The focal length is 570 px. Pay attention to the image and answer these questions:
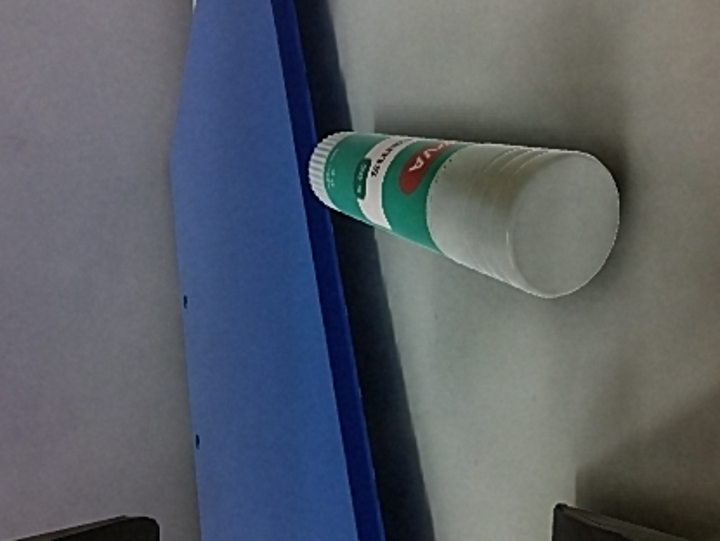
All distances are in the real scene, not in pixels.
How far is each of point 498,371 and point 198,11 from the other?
0.846 ft

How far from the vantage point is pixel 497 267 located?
7.7 centimetres

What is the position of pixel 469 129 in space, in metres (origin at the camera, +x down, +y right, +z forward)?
(-0.028, 0.022, 0.113)

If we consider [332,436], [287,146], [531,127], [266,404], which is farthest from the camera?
[266,404]

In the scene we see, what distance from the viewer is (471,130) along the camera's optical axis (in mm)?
113

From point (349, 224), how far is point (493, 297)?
0.071 metres

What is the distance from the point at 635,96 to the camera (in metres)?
0.077

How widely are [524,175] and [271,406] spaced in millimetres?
134

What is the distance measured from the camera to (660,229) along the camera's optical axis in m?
0.073

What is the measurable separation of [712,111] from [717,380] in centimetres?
3.2

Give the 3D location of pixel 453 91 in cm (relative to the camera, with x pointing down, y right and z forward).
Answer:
(-3.7, 1.9, 11.9)

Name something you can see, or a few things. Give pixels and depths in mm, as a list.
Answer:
- blue folder [273,536]: 183 mm
- green glue stick [394,170]: 101 mm

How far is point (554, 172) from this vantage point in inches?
2.82

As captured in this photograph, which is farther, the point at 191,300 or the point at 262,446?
the point at 191,300

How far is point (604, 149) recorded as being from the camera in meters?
0.082

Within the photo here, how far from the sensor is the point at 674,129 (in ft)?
0.236

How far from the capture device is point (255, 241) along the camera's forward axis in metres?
0.198

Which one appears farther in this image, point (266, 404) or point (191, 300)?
point (191, 300)
